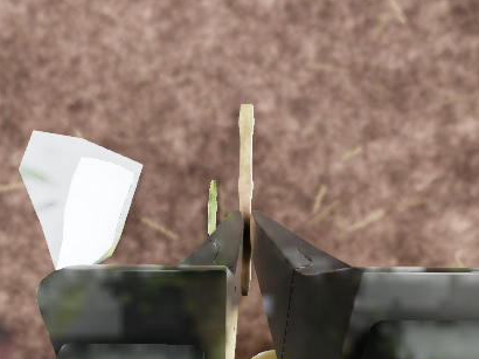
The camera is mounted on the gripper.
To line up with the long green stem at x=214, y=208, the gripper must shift left.
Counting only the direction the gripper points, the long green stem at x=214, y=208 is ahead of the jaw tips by 0.066 meters.
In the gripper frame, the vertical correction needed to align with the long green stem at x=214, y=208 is 0.026 meters down.
